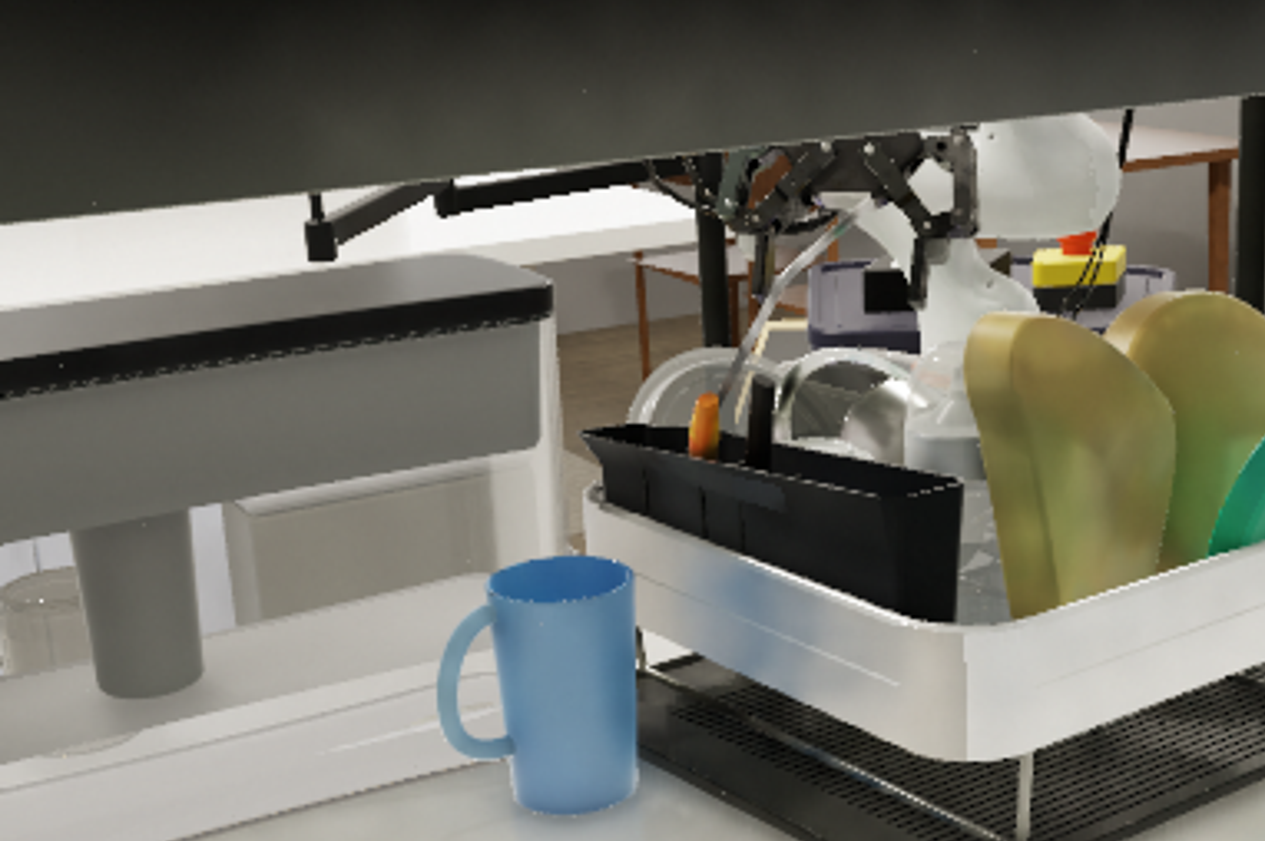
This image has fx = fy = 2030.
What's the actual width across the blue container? 9.9 centimetres
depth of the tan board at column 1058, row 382 99.5 centimetres
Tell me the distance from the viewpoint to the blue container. 101.7 centimetres
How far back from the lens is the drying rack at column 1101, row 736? 109.1 centimetres
